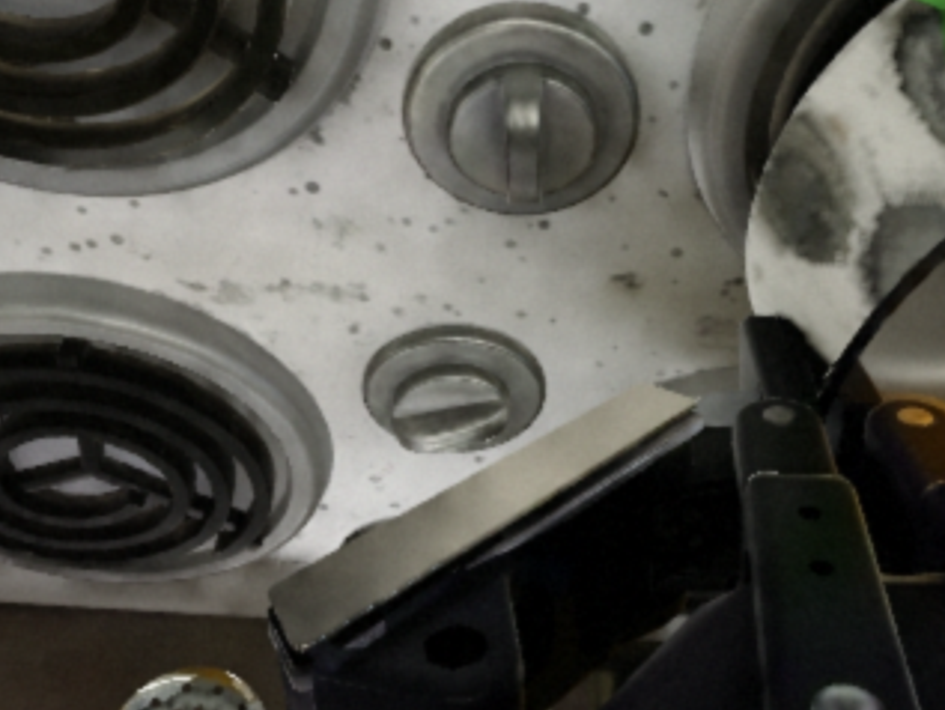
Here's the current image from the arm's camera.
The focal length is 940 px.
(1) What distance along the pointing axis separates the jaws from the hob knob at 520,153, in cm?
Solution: 4.2 centimetres
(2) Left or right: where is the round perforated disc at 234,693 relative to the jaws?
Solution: Left
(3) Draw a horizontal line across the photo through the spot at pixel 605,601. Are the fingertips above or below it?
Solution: Above
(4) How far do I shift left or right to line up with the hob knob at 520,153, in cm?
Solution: 5.1 centimetres to the left
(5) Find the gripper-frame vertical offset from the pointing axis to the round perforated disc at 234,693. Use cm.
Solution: 13.6 centimetres down
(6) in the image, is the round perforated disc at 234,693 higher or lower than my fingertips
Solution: Lower
